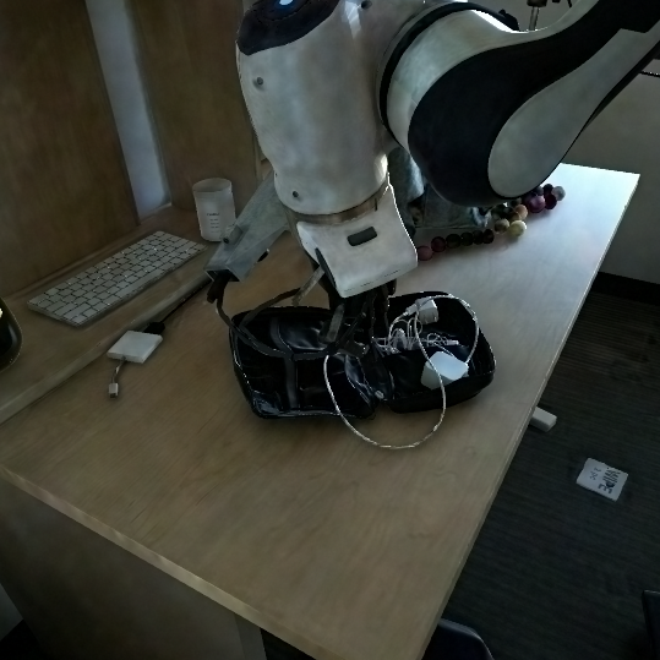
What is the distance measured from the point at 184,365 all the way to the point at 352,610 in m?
0.417

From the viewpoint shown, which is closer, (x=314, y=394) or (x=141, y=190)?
(x=314, y=394)

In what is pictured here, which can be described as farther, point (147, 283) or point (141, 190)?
point (141, 190)

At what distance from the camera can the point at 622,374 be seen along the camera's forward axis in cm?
190.0

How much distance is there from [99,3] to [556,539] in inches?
57.01

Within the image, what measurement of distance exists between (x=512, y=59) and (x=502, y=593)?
1253 mm

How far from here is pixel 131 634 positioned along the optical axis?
832 millimetres

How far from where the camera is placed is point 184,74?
103.1 centimetres

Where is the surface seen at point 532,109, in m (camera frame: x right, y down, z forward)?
(0.112, -0.122, 0.332)

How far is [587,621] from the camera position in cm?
124.4

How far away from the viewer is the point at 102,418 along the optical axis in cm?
73.3

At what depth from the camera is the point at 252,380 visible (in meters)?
0.766

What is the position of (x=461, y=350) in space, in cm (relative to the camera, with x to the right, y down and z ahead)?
(17.3, 2.8, 78.6)

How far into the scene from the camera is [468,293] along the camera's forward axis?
0.933 m

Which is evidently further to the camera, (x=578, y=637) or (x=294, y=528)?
(x=578, y=637)

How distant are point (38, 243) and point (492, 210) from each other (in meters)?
0.796

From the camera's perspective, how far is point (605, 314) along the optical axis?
218.2 centimetres
